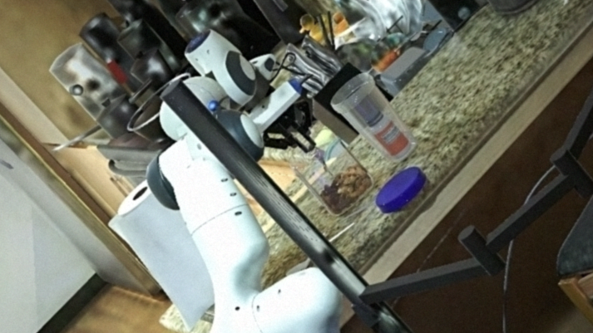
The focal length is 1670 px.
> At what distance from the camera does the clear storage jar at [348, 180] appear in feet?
11.3 feet
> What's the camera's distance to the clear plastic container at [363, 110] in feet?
11.2 feet
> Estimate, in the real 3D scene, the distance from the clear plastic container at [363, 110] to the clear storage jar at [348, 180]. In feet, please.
0.5 feet
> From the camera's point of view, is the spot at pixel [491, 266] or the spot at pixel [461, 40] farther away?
the spot at pixel [461, 40]
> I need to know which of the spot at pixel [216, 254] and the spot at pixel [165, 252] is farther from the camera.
the spot at pixel [165, 252]
